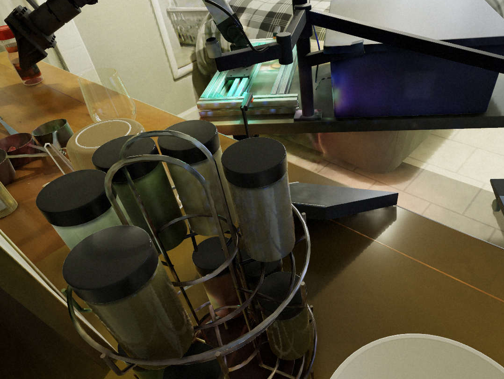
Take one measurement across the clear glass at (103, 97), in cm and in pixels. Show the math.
True span ≈ 8.1 cm
Opposite edges: (86, 104), (127, 90)
Apparent span = √((127 - 86)² + (104 - 90)²) = 43 px
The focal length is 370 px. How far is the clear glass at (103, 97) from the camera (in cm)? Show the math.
Distance from the camera = focal length × true span / apparent span = 370 × 8.1 / 43 = 69.7 cm
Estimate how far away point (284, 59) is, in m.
0.69
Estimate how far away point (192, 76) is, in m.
2.50
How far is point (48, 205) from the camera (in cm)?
22.1
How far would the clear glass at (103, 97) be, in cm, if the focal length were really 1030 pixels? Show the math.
Distance from the camera = focal length × true span / apparent span = 1030 × 8.1 / 43 = 194.0 cm
